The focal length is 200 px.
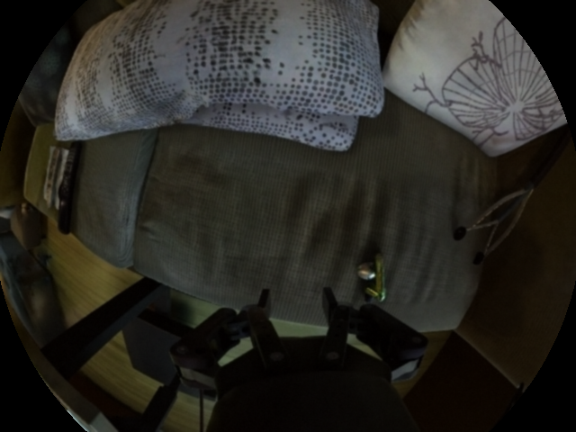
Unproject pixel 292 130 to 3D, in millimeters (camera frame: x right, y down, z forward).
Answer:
(7, -118, 263)

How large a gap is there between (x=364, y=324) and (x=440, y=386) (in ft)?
5.125

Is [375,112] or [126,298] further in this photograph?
[126,298]

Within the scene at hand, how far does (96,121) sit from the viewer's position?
0.189 meters

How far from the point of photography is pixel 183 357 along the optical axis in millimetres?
73

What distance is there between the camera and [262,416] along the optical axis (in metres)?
0.033

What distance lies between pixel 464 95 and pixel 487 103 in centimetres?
4.4

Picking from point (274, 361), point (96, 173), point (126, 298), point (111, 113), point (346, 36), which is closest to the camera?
point (274, 361)

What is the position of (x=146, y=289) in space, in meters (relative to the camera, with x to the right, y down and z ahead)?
(-0.518, 0.268, 0.584)

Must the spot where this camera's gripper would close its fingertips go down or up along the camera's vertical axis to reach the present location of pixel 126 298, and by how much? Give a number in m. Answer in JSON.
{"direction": "down", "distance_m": 0.199}

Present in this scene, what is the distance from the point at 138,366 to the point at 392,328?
1.342m

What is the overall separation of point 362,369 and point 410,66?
37.6 cm

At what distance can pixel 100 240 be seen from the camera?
0.304m

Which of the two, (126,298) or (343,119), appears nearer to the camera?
(343,119)

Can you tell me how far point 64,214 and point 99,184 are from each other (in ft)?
0.517

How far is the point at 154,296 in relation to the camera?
1.978ft

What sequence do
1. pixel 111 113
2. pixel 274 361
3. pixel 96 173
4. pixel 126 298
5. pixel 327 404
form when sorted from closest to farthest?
pixel 327 404 < pixel 274 361 < pixel 111 113 < pixel 96 173 < pixel 126 298

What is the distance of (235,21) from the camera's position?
0.129 m

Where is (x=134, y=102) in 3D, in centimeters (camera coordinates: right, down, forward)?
(-19.1, -14.2, 17.4)

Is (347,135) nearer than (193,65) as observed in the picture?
No

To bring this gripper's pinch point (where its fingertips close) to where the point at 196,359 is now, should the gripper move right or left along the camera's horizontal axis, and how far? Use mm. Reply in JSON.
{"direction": "left", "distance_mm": 52}

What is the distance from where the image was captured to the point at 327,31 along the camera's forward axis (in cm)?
13.8

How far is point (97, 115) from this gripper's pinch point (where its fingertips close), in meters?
0.370

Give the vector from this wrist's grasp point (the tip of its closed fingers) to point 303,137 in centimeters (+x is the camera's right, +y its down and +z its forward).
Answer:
(1.4, -18.6, 9.0)

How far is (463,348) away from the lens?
733mm

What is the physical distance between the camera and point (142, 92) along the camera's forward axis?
16.4 centimetres

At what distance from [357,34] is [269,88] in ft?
0.392
